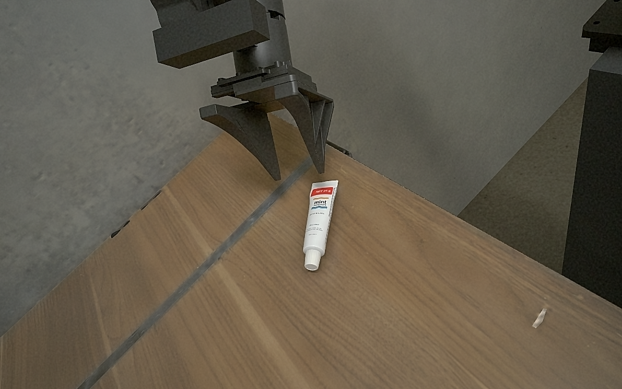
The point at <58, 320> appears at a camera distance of 54.8 centimetres.
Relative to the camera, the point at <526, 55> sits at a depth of 110.7 centimetres.
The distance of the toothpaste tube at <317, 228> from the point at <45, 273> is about 48.5 centimetres.
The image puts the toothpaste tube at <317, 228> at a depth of 40.5 centimetres.
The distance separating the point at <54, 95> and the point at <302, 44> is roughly 40.0 centimetres.
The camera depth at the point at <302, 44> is 67.0 centimetres.
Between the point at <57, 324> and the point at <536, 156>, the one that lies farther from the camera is the point at <536, 156>.
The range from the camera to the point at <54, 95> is 49.6 centimetres.
